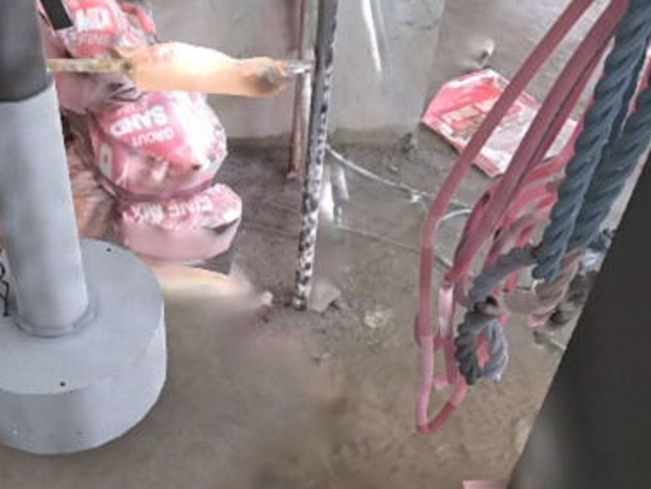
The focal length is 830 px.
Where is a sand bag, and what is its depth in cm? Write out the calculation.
Pixel: (144, 146)
Opposite edges: (95, 156), (222, 127)
Size in pixels = √((222 − 95)² + (156 − 127)²) = 130 px
Physical size ≈ 37.7 cm
Depth = focal length × physical size ÷ size in pixels = 830 × 37.7 ÷ 130 = 240.7 cm
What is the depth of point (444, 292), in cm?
124.5
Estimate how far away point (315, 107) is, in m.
1.864
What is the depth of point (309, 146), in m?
1.937
